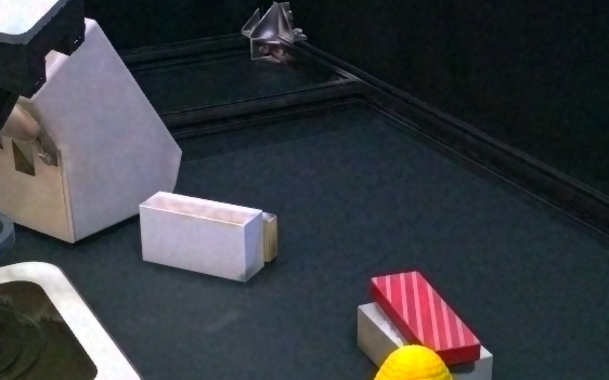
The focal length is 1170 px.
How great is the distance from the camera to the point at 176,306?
0.633 m

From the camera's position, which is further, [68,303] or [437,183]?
[437,183]

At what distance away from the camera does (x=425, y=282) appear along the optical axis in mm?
582

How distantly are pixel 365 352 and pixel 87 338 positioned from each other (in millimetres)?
139

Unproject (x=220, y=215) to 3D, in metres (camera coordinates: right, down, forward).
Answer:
(-0.047, 0.015, 0.655)

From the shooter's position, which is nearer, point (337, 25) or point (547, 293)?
point (547, 293)

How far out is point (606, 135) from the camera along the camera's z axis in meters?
0.713

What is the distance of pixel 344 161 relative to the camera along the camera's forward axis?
82.8 cm

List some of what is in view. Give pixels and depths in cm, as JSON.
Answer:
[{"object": "striped block", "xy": [423, 314], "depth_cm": 55.2}, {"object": "rectangular block", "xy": [271, 241], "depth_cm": 67.2}]

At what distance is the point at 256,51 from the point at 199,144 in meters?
0.219

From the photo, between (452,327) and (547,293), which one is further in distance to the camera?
(547,293)

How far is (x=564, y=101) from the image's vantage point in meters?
0.743

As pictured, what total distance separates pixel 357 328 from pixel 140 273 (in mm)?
138

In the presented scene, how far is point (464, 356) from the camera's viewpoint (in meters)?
0.527

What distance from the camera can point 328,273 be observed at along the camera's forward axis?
2.195ft

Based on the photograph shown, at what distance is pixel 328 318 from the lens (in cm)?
62.0

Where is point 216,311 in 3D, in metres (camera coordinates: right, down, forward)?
(-0.047, 0.065, 0.629)

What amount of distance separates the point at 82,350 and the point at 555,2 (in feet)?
1.239
